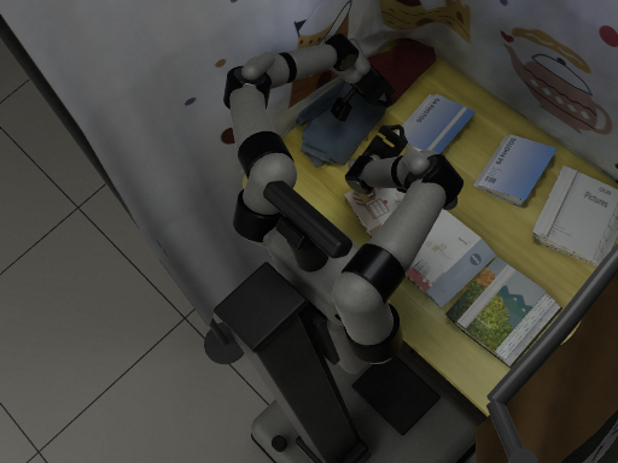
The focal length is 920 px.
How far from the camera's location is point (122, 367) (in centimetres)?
289.9

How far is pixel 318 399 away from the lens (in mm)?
1938

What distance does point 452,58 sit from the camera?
2.275m

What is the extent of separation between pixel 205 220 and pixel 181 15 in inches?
28.17

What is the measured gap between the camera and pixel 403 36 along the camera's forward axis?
7.742 ft

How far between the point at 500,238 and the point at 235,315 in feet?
2.517

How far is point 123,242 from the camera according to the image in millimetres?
3102

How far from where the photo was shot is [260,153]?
5.250ft

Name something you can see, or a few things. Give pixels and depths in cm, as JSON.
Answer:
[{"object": "blue album", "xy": [516, 183], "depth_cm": 209.3}, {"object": "green landscape album", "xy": [514, 323], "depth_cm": 195.5}, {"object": "white album", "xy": [573, 200], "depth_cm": 204.9}]

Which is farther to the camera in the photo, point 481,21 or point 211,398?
point 211,398

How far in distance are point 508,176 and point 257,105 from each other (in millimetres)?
689

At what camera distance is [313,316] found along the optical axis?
1.668 m

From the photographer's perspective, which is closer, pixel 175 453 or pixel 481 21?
pixel 481 21

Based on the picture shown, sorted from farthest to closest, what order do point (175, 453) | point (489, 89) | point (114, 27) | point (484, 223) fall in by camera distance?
point (175, 453) → point (489, 89) → point (484, 223) → point (114, 27)

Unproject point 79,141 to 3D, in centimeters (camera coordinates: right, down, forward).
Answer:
(-45.2, -17.7, 180.9)

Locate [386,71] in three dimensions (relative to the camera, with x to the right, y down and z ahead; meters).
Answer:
(0.194, -0.398, 2.287)

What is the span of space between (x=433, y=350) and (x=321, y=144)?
576mm

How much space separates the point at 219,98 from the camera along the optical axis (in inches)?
76.89
